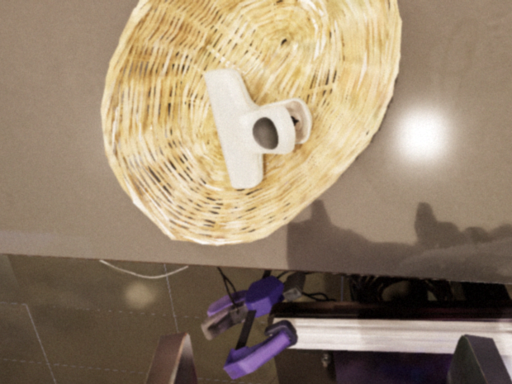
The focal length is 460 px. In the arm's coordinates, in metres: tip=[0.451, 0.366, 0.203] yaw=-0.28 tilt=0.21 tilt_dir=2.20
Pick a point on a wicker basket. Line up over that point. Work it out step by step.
Wicker basket: at (372, 25)
Spot straight below the gripper: (354, 129)
Error right in the image ≈ 0.007 m
Error up in the image ≈ 0.060 m
Image right, in the arm's axes = (cos(yaw), sin(yaw)) = (cos(-0.28), sin(-0.28)) = (0.961, -0.276)
Image up, in the arm's axes = (-sin(yaw), cos(yaw)) = (0.276, 0.961)
Move = error right × image right + error up × image up = 0.007 × (0.961, -0.276) + 0.060 × (0.276, 0.961) = (0.023, 0.056) m
Target = tip + move = (0.451, 0.366) + (0.023, 0.056) = (0.474, 0.422) m
Distance to move = √(0.023² + 0.056²) = 0.061 m
Already lined up (within 0.02 m)? 0.061 ≥ 0.02, so no
